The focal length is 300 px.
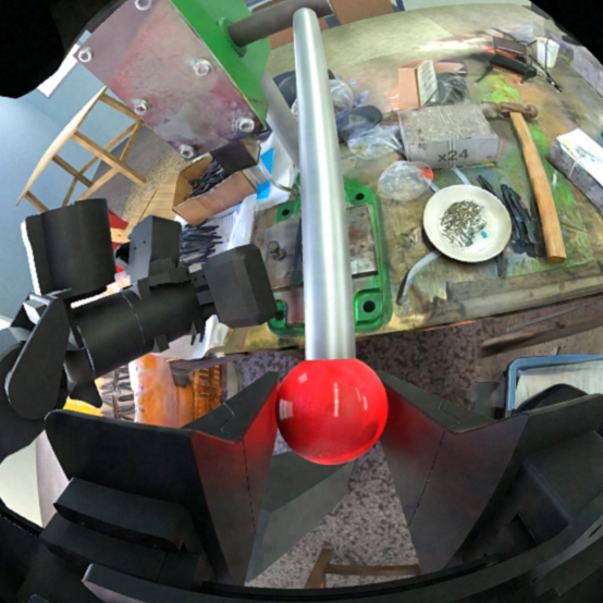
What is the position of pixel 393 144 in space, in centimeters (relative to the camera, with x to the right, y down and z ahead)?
(15.7, -26.6, 44.0)

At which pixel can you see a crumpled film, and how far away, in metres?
(368, 140), 0.458 metres

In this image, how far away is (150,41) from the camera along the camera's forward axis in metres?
0.112

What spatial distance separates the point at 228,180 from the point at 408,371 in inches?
27.50

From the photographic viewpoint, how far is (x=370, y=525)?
0.693m

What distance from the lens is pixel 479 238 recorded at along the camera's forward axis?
340mm

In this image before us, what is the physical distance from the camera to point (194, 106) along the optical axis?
0.540 ft

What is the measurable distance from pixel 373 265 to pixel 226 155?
204 mm

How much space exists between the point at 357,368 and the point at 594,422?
6.4 cm

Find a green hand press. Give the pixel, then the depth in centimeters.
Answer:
(164, 48), 11.8 centimeters

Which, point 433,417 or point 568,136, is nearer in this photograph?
point 433,417

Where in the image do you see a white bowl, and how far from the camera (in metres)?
(494, 226), 0.334 metres

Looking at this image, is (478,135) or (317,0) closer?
(317,0)

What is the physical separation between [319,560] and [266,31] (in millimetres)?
1063

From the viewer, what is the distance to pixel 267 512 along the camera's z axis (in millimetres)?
329

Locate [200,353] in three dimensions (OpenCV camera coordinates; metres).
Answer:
(-0.157, 0.081, 0.443)

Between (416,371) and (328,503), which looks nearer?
(328,503)

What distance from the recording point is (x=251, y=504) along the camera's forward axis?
0.060 m

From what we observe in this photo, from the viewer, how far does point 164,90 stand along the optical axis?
149 mm

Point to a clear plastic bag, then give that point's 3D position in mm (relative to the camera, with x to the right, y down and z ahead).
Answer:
[408, 183], at (153, -168, 383)

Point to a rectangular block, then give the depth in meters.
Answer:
(597, 196), 0.265 meters

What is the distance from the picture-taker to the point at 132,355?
197 mm
